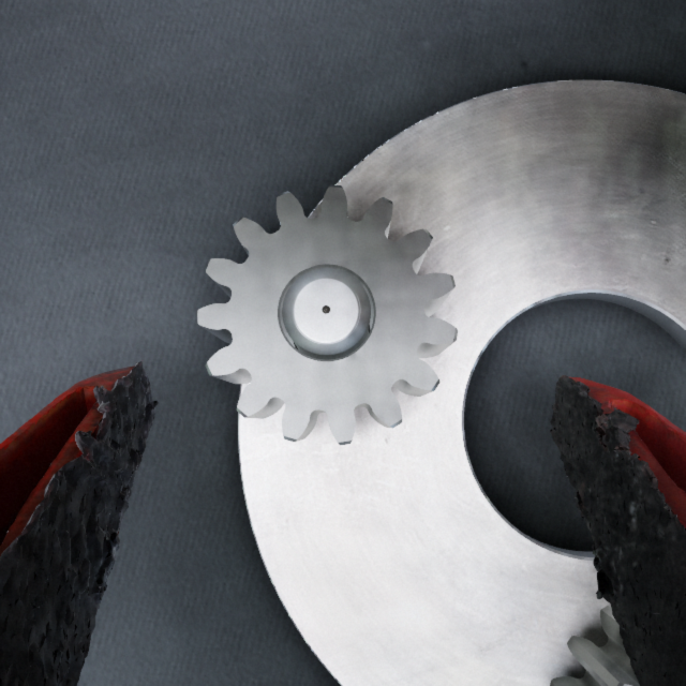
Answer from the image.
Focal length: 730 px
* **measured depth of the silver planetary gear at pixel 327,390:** 116 millimetres
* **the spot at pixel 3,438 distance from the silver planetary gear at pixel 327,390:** 75 millimetres
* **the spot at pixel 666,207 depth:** 144 millimetres
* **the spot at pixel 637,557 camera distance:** 80 millimetres
